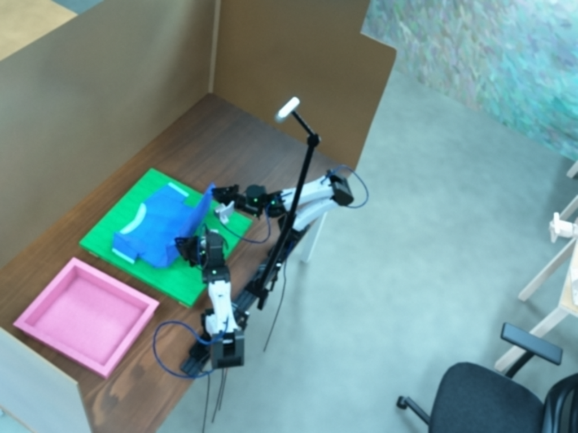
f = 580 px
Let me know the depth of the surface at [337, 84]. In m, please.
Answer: 2.38
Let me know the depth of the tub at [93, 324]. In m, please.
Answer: 1.99
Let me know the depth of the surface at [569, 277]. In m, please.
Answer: 2.49
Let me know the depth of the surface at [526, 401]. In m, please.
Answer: 2.39
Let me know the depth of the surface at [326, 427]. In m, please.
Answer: 2.67
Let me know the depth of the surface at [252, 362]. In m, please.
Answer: 2.80
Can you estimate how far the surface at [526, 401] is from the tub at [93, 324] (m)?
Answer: 1.74
